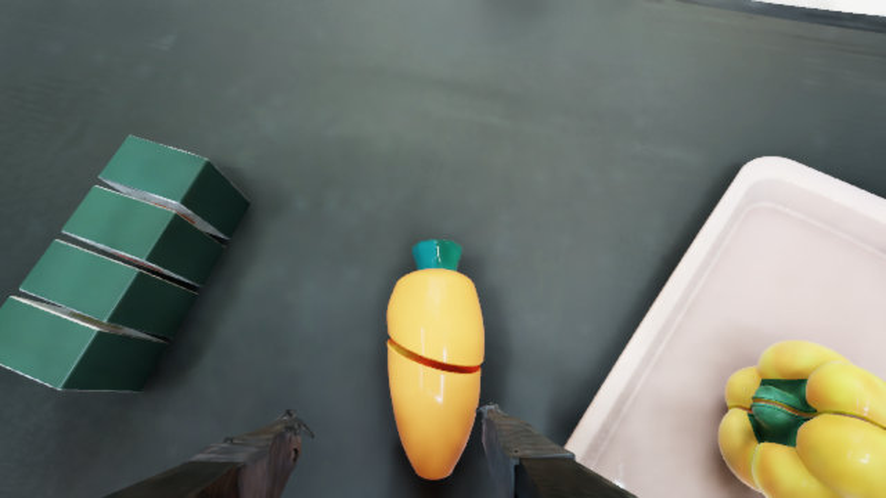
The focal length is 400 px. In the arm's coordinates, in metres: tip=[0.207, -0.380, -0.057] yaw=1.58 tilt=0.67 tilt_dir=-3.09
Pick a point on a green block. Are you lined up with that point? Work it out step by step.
Green block: at (89, 284)
Spot straight below the gripper: (406, 418)
Offset right in the picture ≈ -0.113 m
Offset up in the picture ≈ 0.043 m
Picture right, in the arm's axes = (cos(yaw), sin(yaw)) = (cos(1.58), sin(1.58)) = (-0.009, 1.000)
Picture up, in the arm's axes = (-sin(yaw), cos(yaw)) = (-1.000, -0.009)
Move = offset right × picture right + offset up × picture up = -0.113 × (-0.009, 1.000) + 0.043 × (-1.000, -0.009) = (-0.042, -0.113) m
New position = tip + move = (0.207, -0.380) + (-0.042, -0.113) = (0.165, -0.493) m
Length of the move = √((-0.042)² + (-0.113)²) = 0.121 m
Lined up (within 0.02 m)? 0.121 ≥ 0.02, so no
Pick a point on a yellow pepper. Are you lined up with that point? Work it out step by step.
Yellow pepper: at (799, 379)
Spot straight below the gripper: (406, 418)
Offset right in the picture ≈ 0.124 m
Offset up in the picture ≈ 0.012 m
Picture right, in the arm's axes = (cos(yaw), sin(yaw)) = (cos(1.58), sin(1.58)) = (-0.009, 1.000)
Picture up, in the arm's axes = (-sin(yaw), cos(yaw)) = (-1.000, -0.009)
Move = offset right × picture right + offset up × picture up = 0.124 × (-0.009, 1.000) + 0.012 × (-1.000, -0.009) = (-0.013, 0.124) m
New position = tip + move = (0.207, -0.380) + (-0.013, 0.124) = (0.194, -0.256) m
Length of the move = √((-0.013)² + 0.124²) = 0.125 m
Lined up (within 0.02 m)? 0.125 ≥ 0.02, so no
